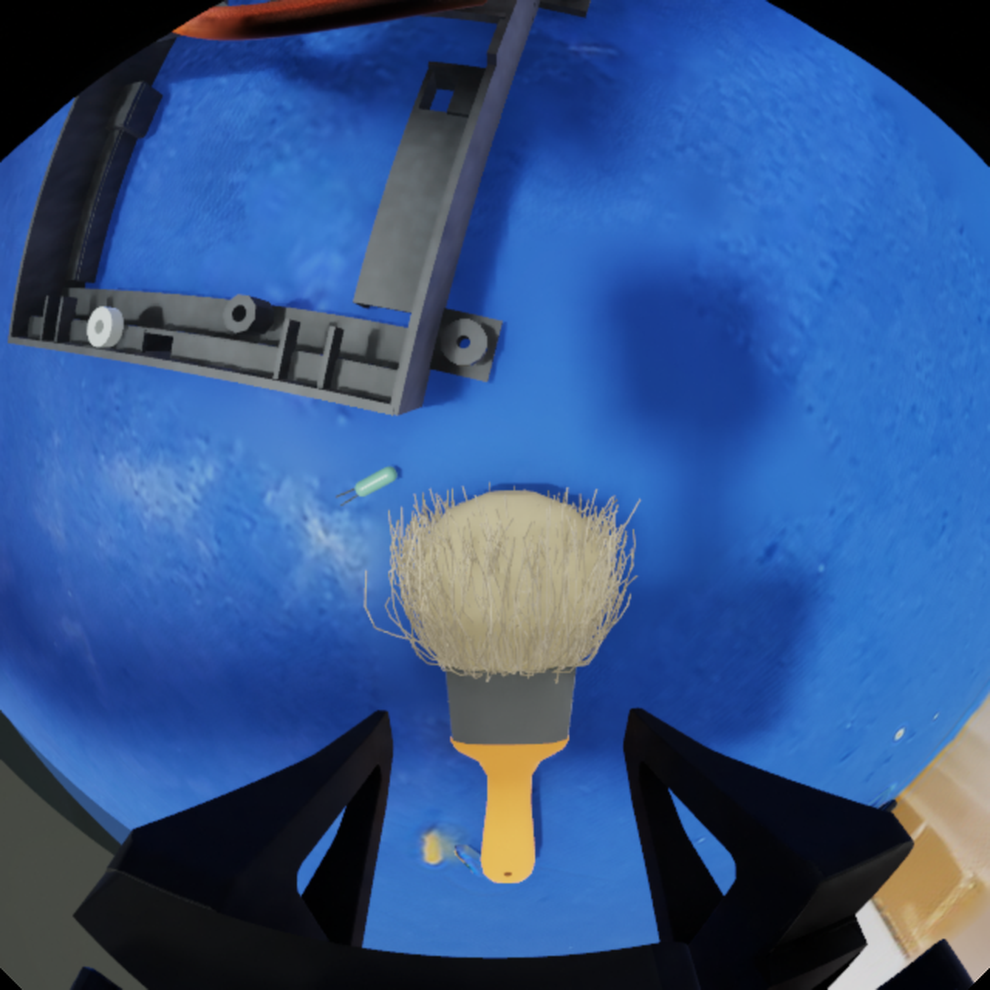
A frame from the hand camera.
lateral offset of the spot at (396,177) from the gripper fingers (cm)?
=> 2.6 cm to the left
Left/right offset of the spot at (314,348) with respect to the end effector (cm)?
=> 4.5 cm to the left
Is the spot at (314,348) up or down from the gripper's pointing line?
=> up
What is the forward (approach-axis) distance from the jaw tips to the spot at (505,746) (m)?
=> 0.008 m
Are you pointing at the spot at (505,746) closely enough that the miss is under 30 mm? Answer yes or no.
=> yes
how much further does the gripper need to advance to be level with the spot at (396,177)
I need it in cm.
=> 1.1 cm
